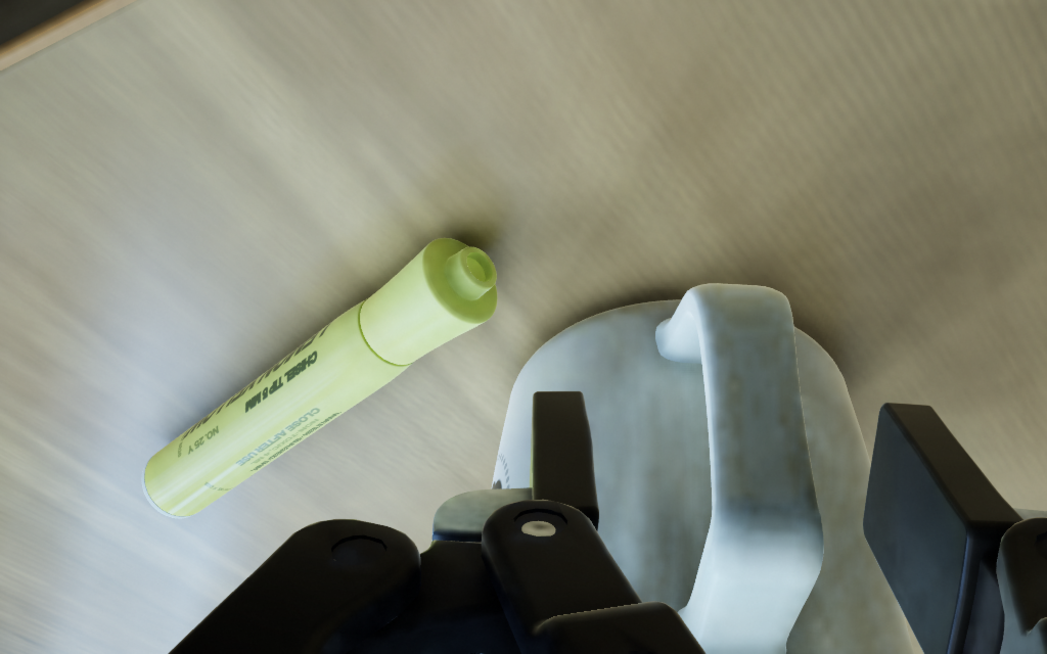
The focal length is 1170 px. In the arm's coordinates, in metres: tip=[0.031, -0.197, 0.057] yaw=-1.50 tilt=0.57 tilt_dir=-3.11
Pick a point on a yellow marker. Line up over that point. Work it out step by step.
Yellow marker: at (347, 362)
Where the gripper would land: (708, 286)
Gap right in the picture ≈ -0.066 m
Gap up in the picture ≈ -0.047 m
Picture right, in the arm's axes = (cos(yaw), sin(yaw)) = (cos(-1.50), sin(-1.50)) = (0.071, -0.997)
Picture up, in the arm's axes = (-sin(yaw), cos(yaw)) = (0.997, 0.071)
Move = gap right × picture right + gap up × picture up = -0.066 × (0.071, -0.997) + (-0.047) × (0.997, 0.071) = (-0.052, 0.062) m
New position = tip + move = (0.031, -0.197) + (-0.052, 0.062) = (-0.021, -0.135) m
Length of the move = √((-0.052)² + 0.062²) = 0.081 m
Lined up to begin with (within 0.02 m)? 0.081 ≥ 0.02, so no
